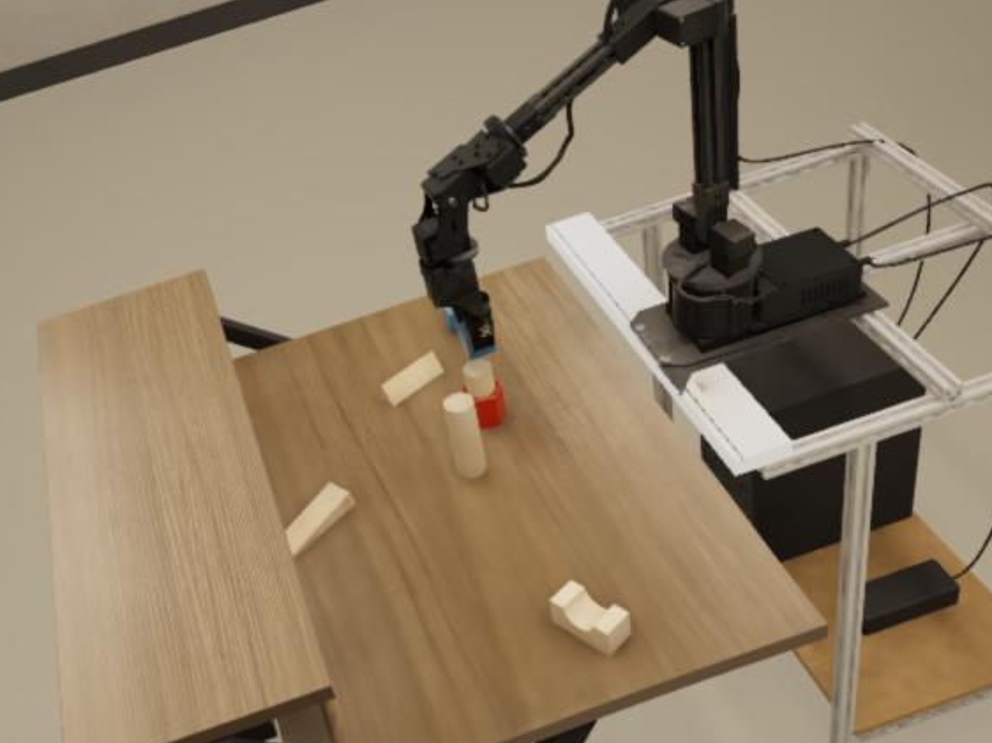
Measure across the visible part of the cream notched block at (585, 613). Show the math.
Actual size ≈ 6.8 cm
Edges: (554, 594), (625, 638)
Size in pixels = √((625 − 554)² + (638 − 594)²) = 84 px
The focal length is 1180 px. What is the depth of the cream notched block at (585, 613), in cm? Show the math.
Distance = focal length × actual size ÷ size in pixels = 1180 × 6.8 ÷ 84 = 95.5 cm
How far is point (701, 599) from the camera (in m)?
1.01
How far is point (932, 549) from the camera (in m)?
1.67
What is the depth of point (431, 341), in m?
1.38
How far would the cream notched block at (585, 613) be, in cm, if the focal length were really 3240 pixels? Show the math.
Distance = focal length × actual size ÷ size in pixels = 3240 × 6.8 ÷ 84 = 262.3 cm
